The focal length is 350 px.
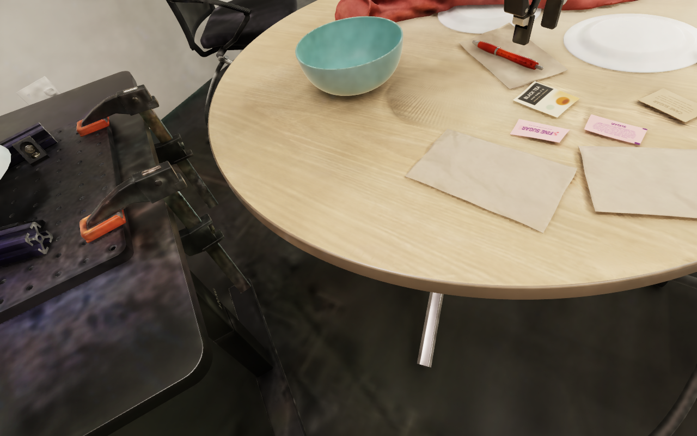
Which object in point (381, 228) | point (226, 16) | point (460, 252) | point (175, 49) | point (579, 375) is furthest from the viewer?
point (175, 49)

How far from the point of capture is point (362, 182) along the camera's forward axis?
0.45 meters

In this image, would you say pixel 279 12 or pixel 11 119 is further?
pixel 279 12

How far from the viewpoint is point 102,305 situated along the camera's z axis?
31.8 cm

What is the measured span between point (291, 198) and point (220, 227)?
3.549 ft

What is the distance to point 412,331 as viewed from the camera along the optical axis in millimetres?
1045

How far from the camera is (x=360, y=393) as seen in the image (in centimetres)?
95.9

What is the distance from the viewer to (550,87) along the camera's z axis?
50.5 cm

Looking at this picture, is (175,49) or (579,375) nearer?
(579,375)

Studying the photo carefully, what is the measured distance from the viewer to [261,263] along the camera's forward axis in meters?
1.29

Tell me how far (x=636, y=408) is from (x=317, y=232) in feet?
3.13

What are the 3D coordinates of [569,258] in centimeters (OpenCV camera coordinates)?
(21.4, 3.9, 34.0)

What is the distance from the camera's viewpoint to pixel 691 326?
938 mm

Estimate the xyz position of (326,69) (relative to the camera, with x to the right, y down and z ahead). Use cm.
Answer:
(-3.1, -21.3, 50.6)

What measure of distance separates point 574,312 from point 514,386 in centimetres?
28.9

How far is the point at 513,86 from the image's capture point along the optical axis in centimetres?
52.3

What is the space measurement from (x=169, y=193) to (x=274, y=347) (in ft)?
2.41

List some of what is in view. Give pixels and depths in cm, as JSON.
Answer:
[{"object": "teal bowl", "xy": [334, 58], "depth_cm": 63.4}, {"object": "beige paper", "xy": [469, 175], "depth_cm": 42.5}, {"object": "white plate", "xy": [660, 51], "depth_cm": 50.8}, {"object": "small tan packet", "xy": [684, 107], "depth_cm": 43.8}, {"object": "small tea bag", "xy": [546, 98], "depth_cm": 48.9}]
